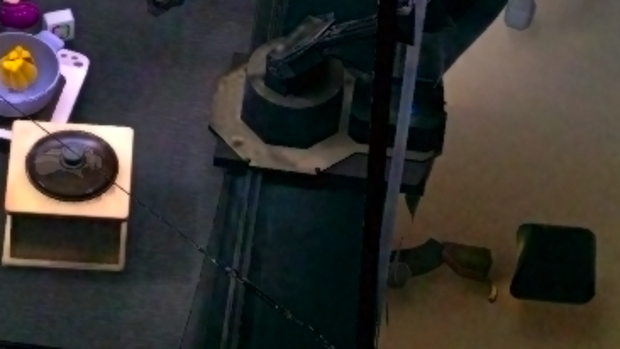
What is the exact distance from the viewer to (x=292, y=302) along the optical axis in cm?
449.3

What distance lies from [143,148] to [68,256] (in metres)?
0.223

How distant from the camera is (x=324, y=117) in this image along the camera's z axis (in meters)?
4.590

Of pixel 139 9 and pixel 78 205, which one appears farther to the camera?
pixel 139 9

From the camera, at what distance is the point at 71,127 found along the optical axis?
177.32 inches

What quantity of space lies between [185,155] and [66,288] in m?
0.269

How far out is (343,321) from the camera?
176.35 inches

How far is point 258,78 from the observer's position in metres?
4.586

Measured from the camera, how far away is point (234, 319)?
4.450 meters

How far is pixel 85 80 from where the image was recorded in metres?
4.708

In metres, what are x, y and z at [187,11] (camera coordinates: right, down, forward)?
(-0.162, -0.216, 4.802)

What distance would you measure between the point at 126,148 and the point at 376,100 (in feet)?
1.922

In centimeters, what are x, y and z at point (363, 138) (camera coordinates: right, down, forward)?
(6.8, -4.6, 461.5)

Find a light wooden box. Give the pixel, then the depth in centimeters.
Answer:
[85, 224], 443.6 centimeters

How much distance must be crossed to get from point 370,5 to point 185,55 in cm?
26.6

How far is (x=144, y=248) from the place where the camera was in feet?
14.863

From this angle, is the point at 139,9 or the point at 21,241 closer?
the point at 21,241

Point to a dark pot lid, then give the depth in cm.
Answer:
(55, 170), 443.8 cm
